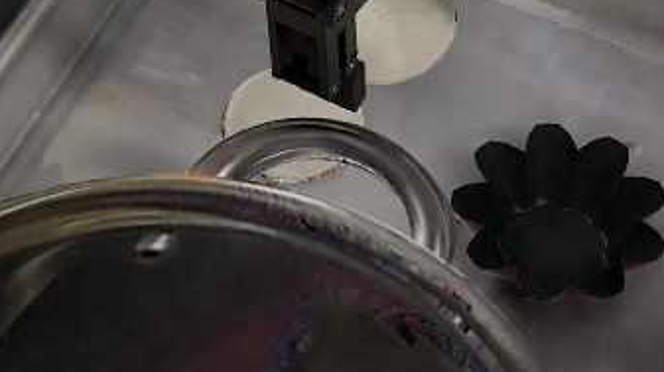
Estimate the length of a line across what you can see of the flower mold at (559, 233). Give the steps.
Actual span: about 5.4 cm
Opposite edges: (559, 126), (559, 295)
Span in pixels = 295 - 126 = 169 px
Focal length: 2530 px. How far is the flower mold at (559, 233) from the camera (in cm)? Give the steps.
Distance from the camera = focal length * actual span / span in pixels = 2530 * 5.4 / 169 = 80.8 cm
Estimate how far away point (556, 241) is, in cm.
79.4
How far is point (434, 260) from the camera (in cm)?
64.1
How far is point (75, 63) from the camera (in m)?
0.809
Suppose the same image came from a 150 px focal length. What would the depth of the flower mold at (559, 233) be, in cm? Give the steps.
Distance from the camera = focal length * actual span / span in pixels = 150 * 5.4 / 169 = 4.8 cm
